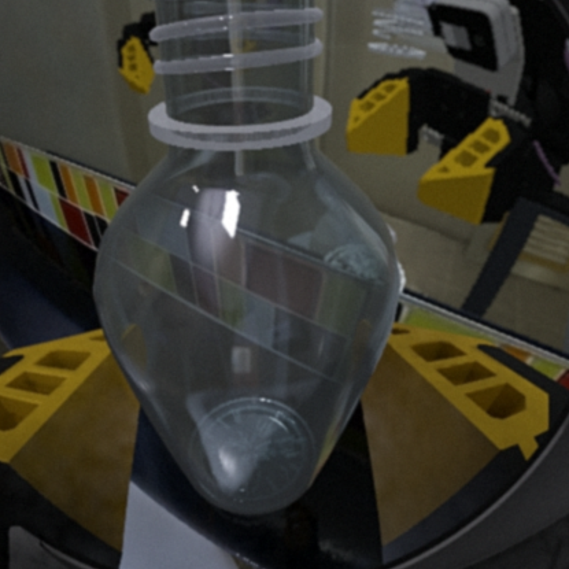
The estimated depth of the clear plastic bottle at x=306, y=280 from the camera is 5 centimeters.
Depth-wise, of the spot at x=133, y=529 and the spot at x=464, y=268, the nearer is the spot at x=464, y=268.
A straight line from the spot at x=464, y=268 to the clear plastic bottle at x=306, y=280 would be 10 centimeters long.
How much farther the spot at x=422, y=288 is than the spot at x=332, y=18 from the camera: 5 centimeters.
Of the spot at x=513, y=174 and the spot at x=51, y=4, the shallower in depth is the spot at x=513, y=174.
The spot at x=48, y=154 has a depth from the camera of 24 centimeters.
